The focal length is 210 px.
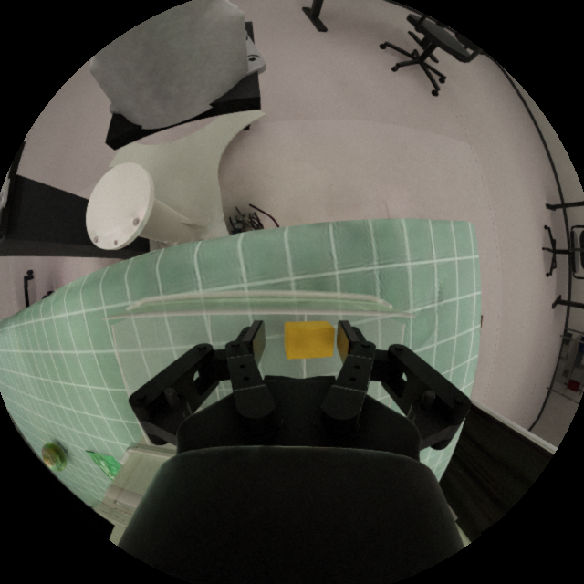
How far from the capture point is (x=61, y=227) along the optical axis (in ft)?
0.92

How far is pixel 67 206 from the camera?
11.45 inches

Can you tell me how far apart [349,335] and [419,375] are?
0.05 m

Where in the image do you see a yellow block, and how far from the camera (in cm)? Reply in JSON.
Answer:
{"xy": [306, 336], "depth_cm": 15.0}

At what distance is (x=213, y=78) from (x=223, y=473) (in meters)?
0.24

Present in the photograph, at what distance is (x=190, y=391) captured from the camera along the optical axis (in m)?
0.09

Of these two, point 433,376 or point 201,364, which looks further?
point 201,364

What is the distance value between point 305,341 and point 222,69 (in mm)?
245

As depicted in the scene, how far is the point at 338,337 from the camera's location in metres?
0.15

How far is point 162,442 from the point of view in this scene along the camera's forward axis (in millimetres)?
63

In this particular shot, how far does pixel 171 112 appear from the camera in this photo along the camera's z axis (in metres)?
0.12

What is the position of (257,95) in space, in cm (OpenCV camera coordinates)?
(-3.2, -18.3, 13.6)

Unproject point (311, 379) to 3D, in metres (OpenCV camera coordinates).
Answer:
(0.008, 0.037, 0.086)

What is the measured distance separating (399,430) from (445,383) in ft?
0.12

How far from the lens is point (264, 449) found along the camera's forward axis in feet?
0.09

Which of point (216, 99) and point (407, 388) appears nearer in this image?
point (407, 388)

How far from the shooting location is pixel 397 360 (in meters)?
0.09

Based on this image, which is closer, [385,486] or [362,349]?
[385,486]
